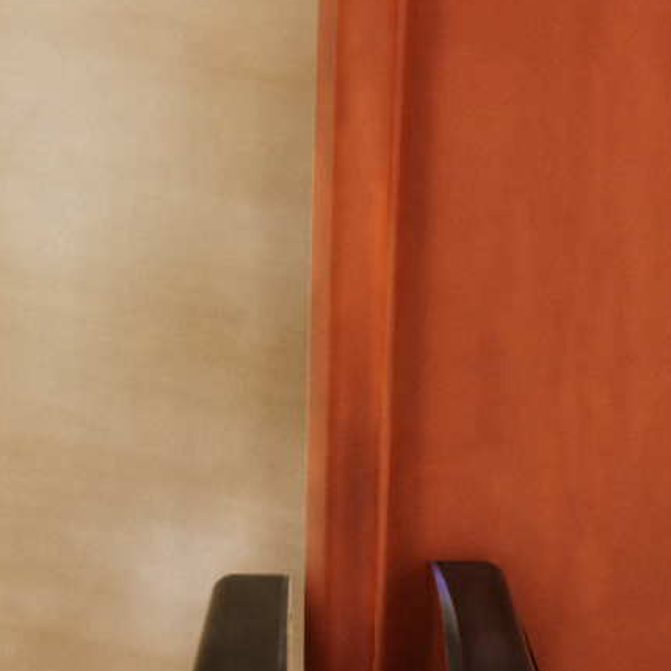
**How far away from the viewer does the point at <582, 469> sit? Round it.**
7 cm.

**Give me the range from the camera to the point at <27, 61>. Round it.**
16 cm.

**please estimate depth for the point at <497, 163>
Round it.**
6 cm.

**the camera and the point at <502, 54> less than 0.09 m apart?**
Yes.

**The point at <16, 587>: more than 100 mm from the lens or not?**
Yes.

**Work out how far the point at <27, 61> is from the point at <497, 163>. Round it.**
13 cm.

